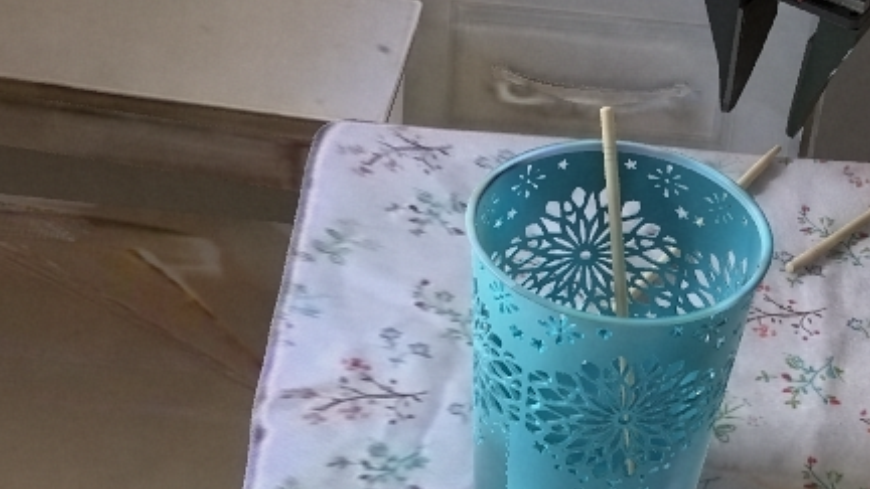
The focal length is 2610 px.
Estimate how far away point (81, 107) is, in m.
1.767
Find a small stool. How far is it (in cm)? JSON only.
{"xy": [119, 63], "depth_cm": 175.0}
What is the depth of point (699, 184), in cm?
115.1
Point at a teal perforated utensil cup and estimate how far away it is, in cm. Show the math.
Pixel: (574, 435)
Endpoints: (473, 358), (736, 351)
Span in the image = √((736 - 473)² + (358 - 351)²) = 263 px
Actual span ≈ 11.3 cm
Distance from the camera = focal length × actual span / span in the image = 2610 × 11.3 / 263 = 112.1 cm
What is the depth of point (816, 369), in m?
1.288
